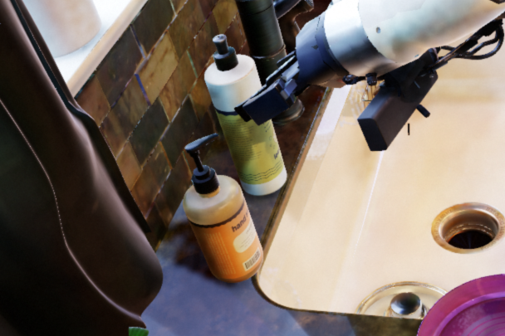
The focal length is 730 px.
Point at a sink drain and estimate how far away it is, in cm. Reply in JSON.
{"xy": [461, 236], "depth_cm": 120.3}
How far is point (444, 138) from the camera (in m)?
1.287
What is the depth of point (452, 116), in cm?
131.7
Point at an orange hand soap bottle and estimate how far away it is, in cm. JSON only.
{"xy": [215, 236], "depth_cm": 80.6}
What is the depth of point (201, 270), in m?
0.902
